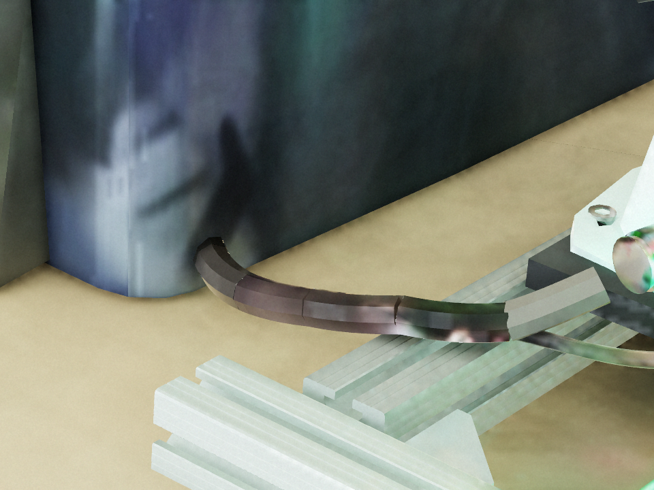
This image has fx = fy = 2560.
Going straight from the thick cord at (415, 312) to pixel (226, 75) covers 136 millimetres.
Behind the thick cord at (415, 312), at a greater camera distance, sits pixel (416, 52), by 164 millimetres.
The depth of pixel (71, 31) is 1014 millimetres.
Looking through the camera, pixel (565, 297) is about 964 millimetres away.
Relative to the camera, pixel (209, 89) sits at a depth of 1028 millimetres.
